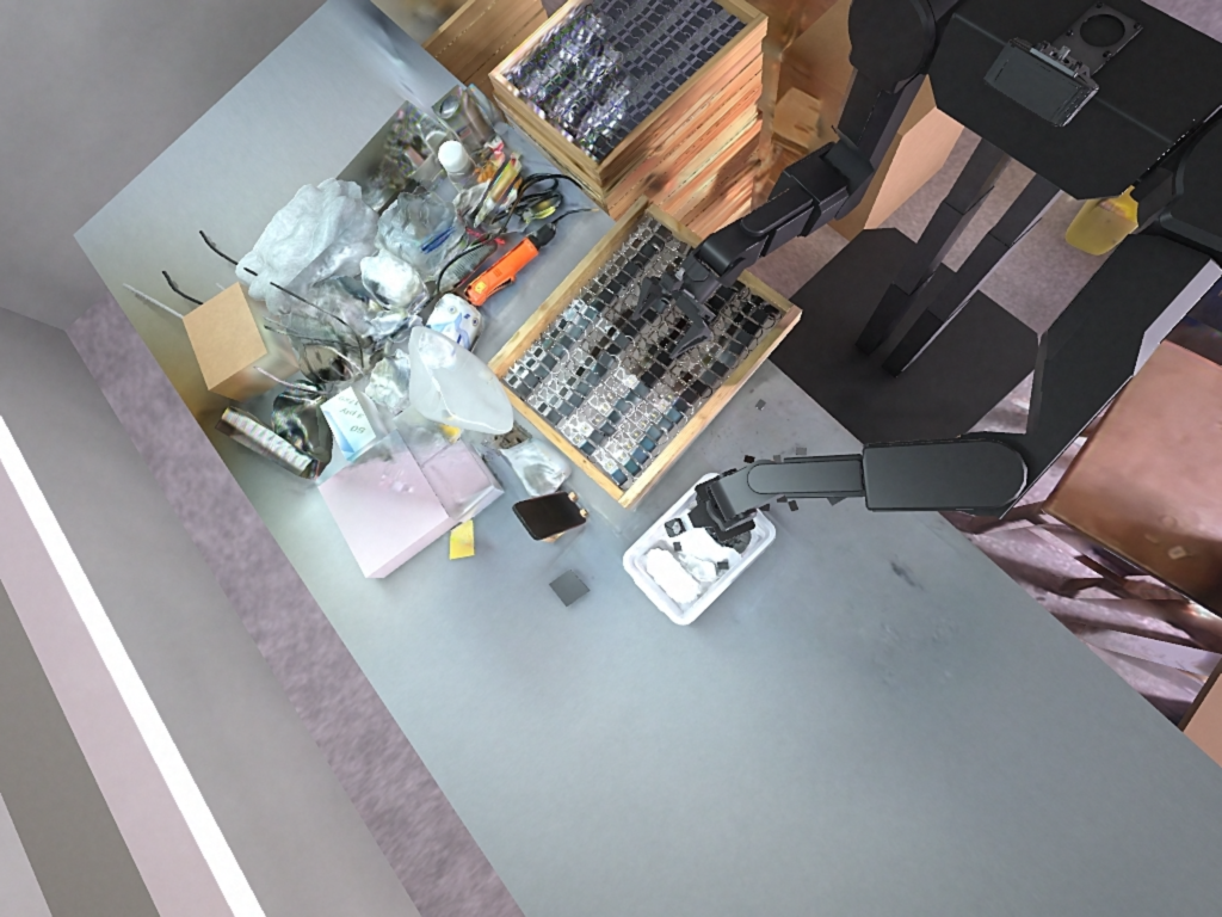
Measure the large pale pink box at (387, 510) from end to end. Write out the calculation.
Physical size ≈ 22.9 cm
Opposite edges: (353, 460), (416, 553)
Size in the image = √((416 - 353)² + (553 - 460)²) = 112 px
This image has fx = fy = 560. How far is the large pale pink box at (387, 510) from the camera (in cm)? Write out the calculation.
Distance from the camera = focal length × physical size / size in the image = 560 × 22.9 / 112 = 114.5 cm
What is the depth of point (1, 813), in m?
1.135
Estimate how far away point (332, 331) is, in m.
1.198
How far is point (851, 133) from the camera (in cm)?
86.6
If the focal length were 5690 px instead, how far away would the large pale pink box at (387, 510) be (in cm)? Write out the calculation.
Distance from the camera = focal length × physical size / size in the image = 5690 × 22.9 / 112 = 1163.4 cm
